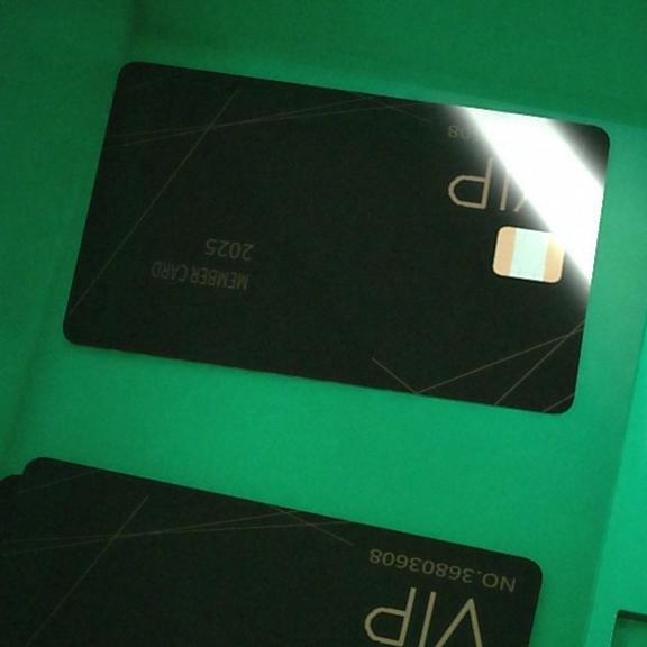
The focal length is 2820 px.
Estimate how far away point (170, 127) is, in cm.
48.2
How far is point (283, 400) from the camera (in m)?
0.463
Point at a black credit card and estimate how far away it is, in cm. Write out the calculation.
Pixel: (400, 285)
Edges: (89, 201), (591, 272)
Apparent size = √((591 − 89)² + (272 − 201)²) = 507 px
Actual size ≈ 8.6 cm
Distance from the camera = focal length × actual size ÷ apparent size = 2820 × 8.6 ÷ 507 = 47.8 cm
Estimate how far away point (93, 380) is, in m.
0.465
